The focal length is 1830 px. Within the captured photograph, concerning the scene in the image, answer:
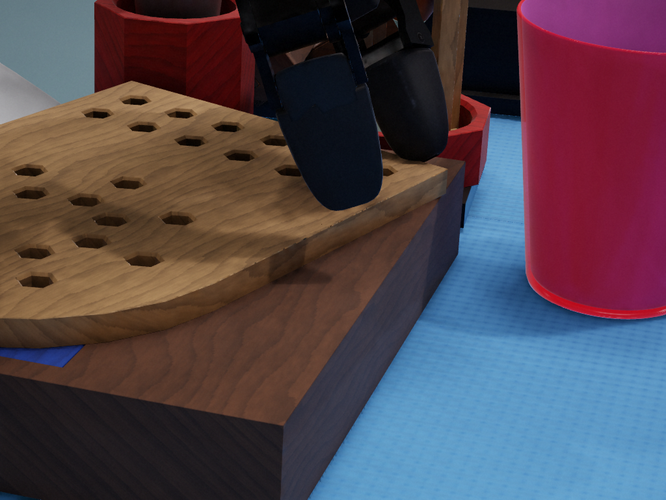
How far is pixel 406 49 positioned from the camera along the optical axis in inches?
21.48

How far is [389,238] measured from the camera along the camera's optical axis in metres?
0.513

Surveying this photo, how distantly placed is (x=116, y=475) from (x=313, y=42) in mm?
119

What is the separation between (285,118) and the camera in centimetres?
46.4

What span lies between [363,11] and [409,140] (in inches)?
1.60

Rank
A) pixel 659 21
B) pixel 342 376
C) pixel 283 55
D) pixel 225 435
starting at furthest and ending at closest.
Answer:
pixel 283 55
pixel 659 21
pixel 342 376
pixel 225 435

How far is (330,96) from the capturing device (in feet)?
1.513

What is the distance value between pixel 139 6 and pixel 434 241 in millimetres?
148

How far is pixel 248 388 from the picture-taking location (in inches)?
16.68

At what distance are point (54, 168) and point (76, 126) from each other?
0.038 meters

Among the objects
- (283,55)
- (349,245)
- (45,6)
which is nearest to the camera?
(349,245)

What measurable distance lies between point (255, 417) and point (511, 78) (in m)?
0.337

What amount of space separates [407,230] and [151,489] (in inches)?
5.10

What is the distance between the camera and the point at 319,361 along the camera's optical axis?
43.9 centimetres

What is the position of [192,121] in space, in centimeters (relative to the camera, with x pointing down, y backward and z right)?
(-4.0, -57.3, -4.4)

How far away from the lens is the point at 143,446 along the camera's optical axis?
42.1cm

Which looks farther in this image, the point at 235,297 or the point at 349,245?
the point at 349,245

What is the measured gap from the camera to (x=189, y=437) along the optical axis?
16.39 inches

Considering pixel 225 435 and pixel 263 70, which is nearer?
pixel 225 435

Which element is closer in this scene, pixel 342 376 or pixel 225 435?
pixel 225 435

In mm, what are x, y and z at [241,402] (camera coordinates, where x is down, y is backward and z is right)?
(35, -417, -21)

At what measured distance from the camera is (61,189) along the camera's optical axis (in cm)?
51.3

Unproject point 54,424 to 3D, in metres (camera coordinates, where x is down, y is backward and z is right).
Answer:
(0.041, -0.426, -0.065)
